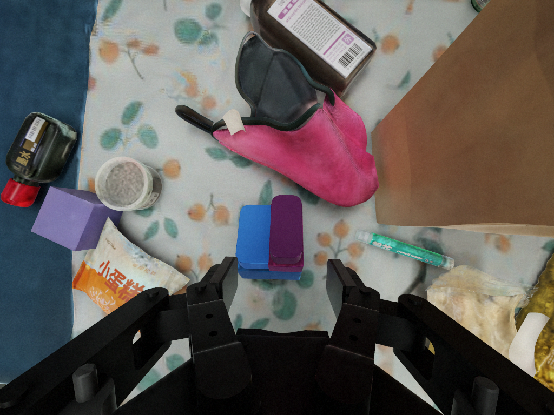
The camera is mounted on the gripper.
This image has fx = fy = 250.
(1) Is the black bottle at pixel <25, 158> nearer the camera than the point at <400, 109> is?
Solution: no
(2) Is the point at <469, 340> nearer the camera than the purple cube at pixel <63, 225> is?
Solution: yes
(3) Is the teal tube at pixel <430, 260> nearer the camera than the purple toy brick at pixel <287, 216> is?
Solution: no
(4) Is the point at <270, 323> nearer the camera than the blue toy brick at pixel <248, 252> is?
Solution: no
(5) Is the point at <261, 247> nearer the camera than the point at <469, 243> is?
Solution: yes
(6) Work out whether the point at <132, 284> or the point at <535, 204> is the more distant one.
Solution: the point at <132, 284>
(7) Length of the straight line joining the teal tube at pixel <430, 260> and the purple toy brick at pixel <287, 216>? (in cm)
Solution: 17.8 cm
